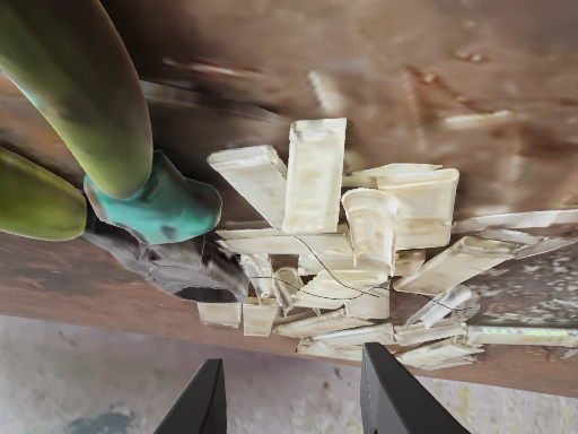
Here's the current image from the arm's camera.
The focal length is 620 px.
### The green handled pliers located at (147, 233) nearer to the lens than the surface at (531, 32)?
No.

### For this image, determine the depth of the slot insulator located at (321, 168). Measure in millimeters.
134 mm.

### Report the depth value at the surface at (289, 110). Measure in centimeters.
12.7 cm.

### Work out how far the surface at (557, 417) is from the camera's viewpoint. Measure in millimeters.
387 mm.

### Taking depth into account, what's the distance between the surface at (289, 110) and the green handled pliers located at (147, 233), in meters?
0.050 m.

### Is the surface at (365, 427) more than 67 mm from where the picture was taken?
Yes.

